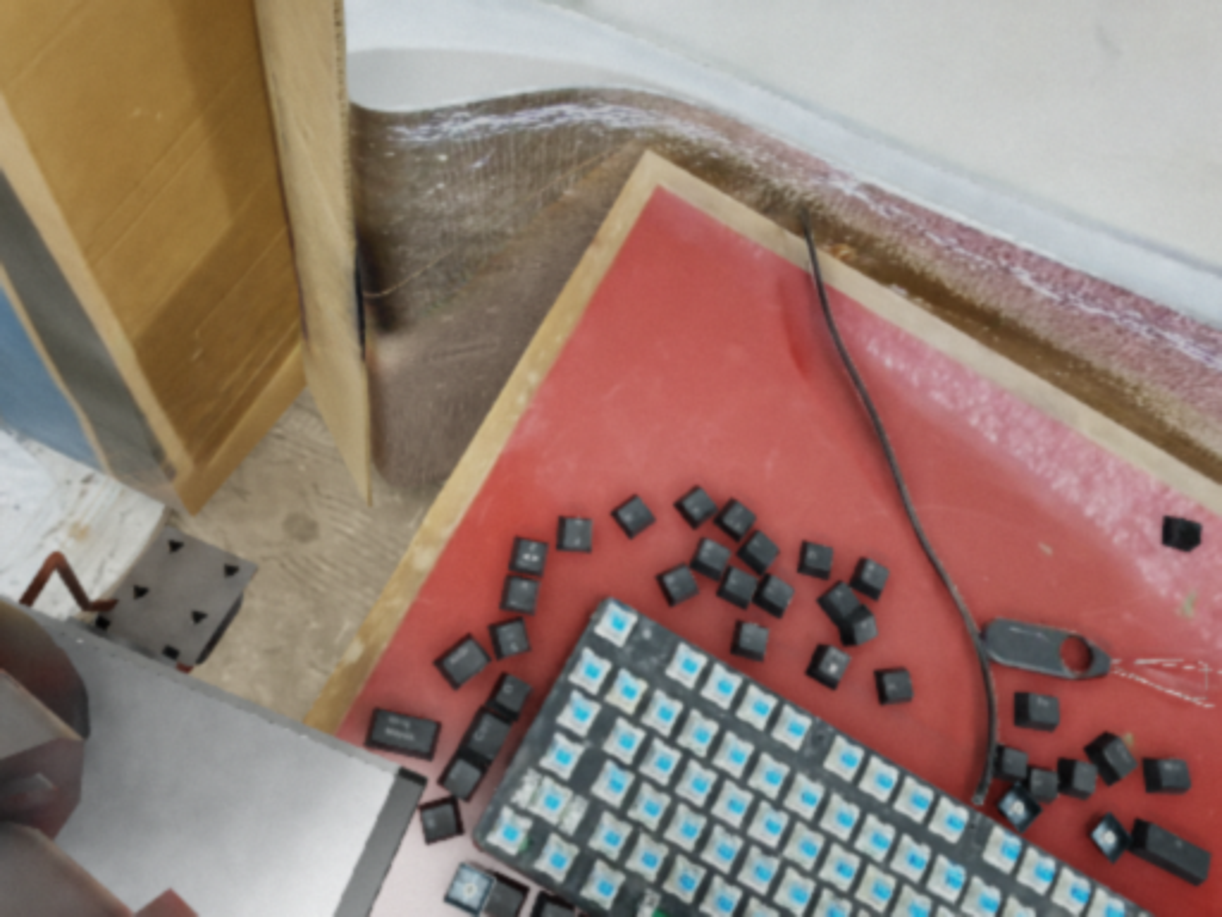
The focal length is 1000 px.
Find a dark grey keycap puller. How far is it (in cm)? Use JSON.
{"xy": [1015, 638], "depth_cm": 52.3}
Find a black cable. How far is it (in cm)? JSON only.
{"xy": [843, 354], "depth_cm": 52.9}
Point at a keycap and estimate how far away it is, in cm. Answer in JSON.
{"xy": [869, 586], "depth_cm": 51.2}
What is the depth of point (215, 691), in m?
0.186
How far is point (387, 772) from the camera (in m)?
0.188
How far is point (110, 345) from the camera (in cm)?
73.4
